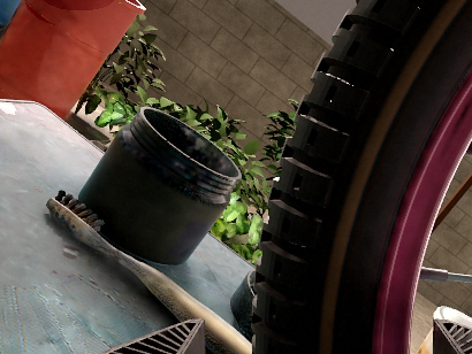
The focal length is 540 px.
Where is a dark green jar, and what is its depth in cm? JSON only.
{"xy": [153, 172], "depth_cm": 33.6}
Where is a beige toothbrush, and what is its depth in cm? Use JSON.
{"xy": [236, 352], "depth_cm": 31.8}
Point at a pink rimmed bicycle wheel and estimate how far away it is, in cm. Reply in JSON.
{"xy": [377, 212], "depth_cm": 15.7}
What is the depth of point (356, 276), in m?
0.160
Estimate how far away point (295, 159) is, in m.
0.166
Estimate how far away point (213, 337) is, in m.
0.318
